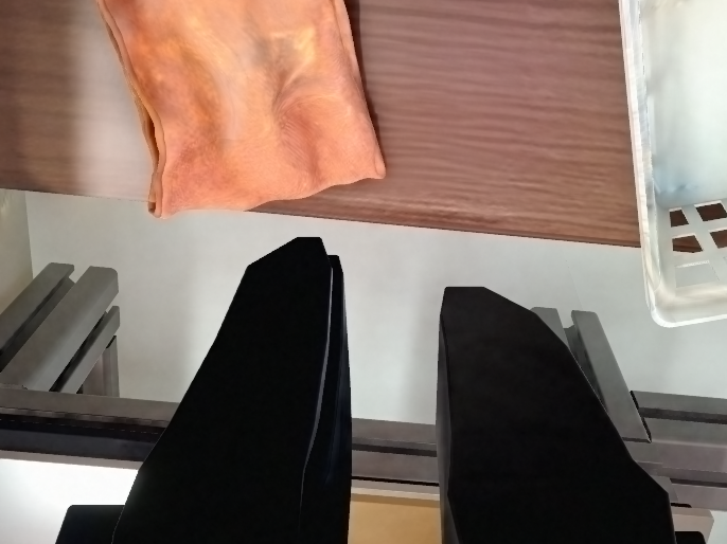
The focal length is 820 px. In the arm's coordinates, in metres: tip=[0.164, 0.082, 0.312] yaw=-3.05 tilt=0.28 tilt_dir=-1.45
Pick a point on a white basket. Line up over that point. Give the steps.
White basket: at (693, 113)
Going straight down, the gripper lands at: (408, 14)
Gap right in the picture ≈ 0.118 m
Gap up in the picture ≈ -0.040 m
Picture right, in the arm's axes = (cos(yaw), sin(yaw)) = (cos(-3.05), sin(-3.05)) = (-0.996, -0.091)
Picture up, in the arm's axes = (-sin(yaw), cos(yaw)) = (0.091, -0.996)
Move = gap right × picture right + gap up × picture up = 0.118 × (-0.996, -0.091) + (-0.040) × (0.091, -0.996) = (-0.121, 0.029) m
Target = tip + move = (0.164, 0.082) + (-0.121, 0.029) = (0.043, 0.111) m
Length of the move = √((-0.121)² + 0.029²) = 0.124 m
Lined up before moving (within 0.02 m)? 0.124 ≥ 0.02, so no
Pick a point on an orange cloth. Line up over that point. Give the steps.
Orange cloth: at (252, 78)
Going straight down, the gripper lands at: (408, 14)
Gap right in the picture ≈ -0.059 m
Gap up in the picture ≈ -0.020 m
Picture right, in the arm's axes = (cos(yaw), sin(yaw)) = (cos(-3.05), sin(-3.05)) = (-0.996, -0.091)
Picture up, in the arm's axes = (-sin(yaw), cos(yaw)) = (0.091, -0.996)
Move = gap right × picture right + gap up × picture up = -0.059 × (-0.996, -0.091) + (-0.020) × (0.091, -0.996) = (0.057, 0.025) m
Target = tip + move = (0.164, 0.082) + (0.057, 0.025) = (0.221, 0.107) m
Length of the move = √(0.057² + 0.025²) = 0.062 m
Lined up before moving (within 0.02 m)? 0.062 ≥ 0.02, so no
